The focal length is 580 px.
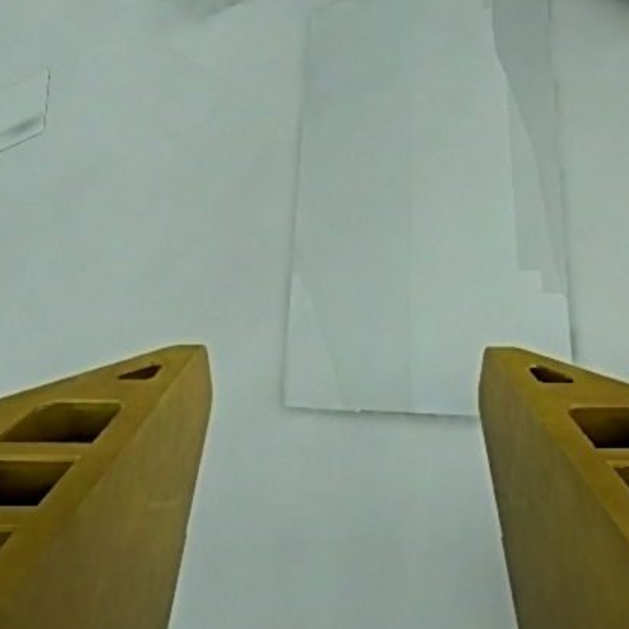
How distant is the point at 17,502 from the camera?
7.6cm

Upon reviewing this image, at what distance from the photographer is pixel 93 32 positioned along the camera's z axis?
45.7cm

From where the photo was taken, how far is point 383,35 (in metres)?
0.31

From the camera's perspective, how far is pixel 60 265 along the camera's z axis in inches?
17.00

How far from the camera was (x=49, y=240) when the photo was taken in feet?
1.45

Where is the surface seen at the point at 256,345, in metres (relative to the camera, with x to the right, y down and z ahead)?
(-0.030, 0.007, 0.337)

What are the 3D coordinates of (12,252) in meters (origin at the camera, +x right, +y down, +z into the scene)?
(-0.229, -0.062, 0.462)

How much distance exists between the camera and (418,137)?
0.29 metres

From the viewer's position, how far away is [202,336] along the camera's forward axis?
1.172ft

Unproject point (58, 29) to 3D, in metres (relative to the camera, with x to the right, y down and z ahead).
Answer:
(-0.226, -0.264, 0.483)

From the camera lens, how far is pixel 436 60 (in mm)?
292

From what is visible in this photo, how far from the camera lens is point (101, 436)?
7.4 cm
